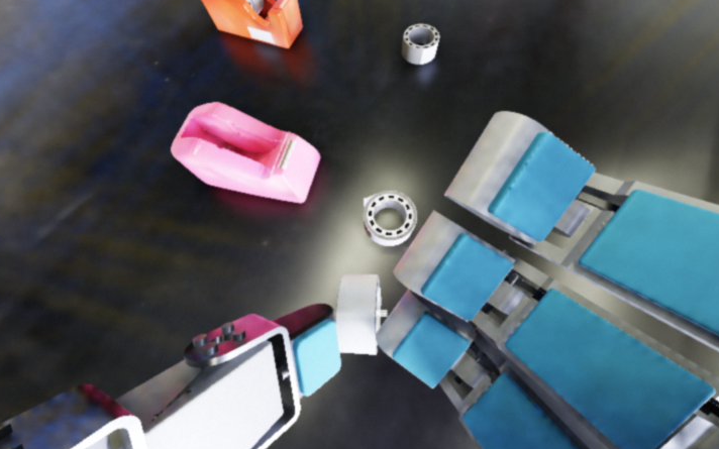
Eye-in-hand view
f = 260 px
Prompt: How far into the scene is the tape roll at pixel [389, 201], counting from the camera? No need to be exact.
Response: 0.20 m.

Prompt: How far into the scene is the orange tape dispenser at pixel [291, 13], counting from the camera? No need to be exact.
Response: 0.26 m.

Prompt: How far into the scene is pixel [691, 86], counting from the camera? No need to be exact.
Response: 0.24 m.

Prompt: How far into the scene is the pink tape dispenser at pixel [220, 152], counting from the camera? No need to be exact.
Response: 0.19 m.

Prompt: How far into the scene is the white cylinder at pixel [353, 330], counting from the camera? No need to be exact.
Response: 0.10 m.

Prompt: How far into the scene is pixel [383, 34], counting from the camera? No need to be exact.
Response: 0.28 m.

